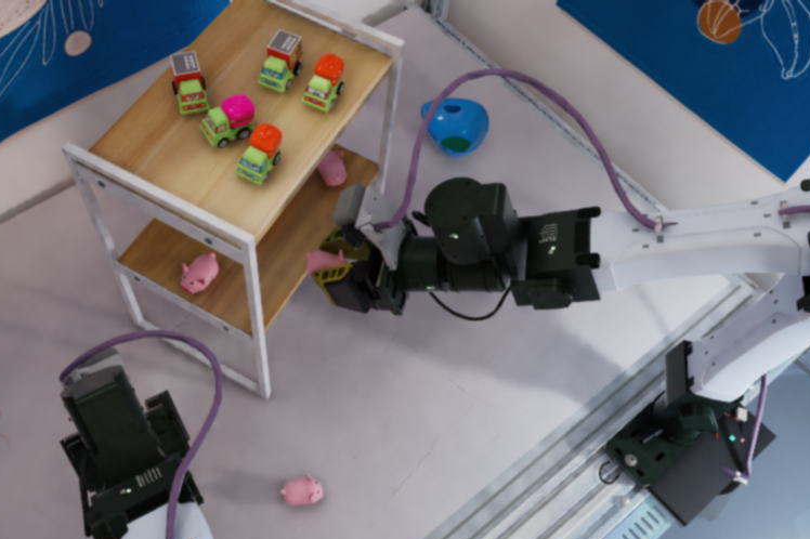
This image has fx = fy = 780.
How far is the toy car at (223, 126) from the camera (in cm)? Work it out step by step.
Real size ≈ 5.6 cm
Edge pixels: (206, 138), (254, 106)
Size in the image = √((254 − 206)² + (138 − 106)²) = 58 px
Distance = focal length × real size / size in the image = 780 × 5.6 / 58 = 75.3 cm
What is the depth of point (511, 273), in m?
0.730
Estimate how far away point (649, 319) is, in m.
1.093
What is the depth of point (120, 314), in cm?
106.8
